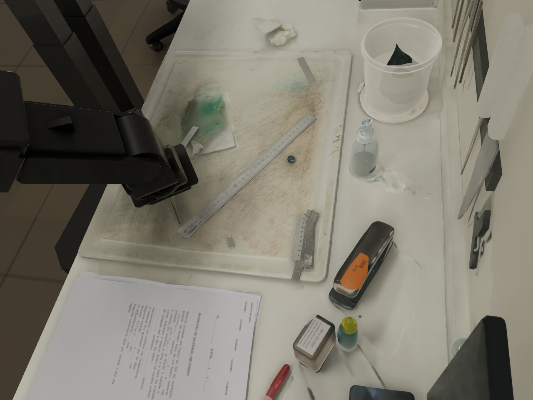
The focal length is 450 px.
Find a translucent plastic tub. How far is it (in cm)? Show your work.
Position in the image: (422, 45)
Opposite edges: (377, 109), (411, 17)
Size in the image = √((411 - 377)² + (109 - 17)²) = 98 px
Real size ≈ 16.0 cm
Distance from the camera = focal length · real size / size in the image = 450 · 16.0 / 98 = 73.5 cm
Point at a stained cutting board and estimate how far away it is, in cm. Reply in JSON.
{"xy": [264, 83], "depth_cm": 89.4}
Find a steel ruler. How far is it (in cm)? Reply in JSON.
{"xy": [237, 186], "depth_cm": 76.2}
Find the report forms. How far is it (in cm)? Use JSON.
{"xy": [88, 275], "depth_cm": 71.7}
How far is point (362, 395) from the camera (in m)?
0.529
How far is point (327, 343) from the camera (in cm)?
53.9
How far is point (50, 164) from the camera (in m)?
0.453
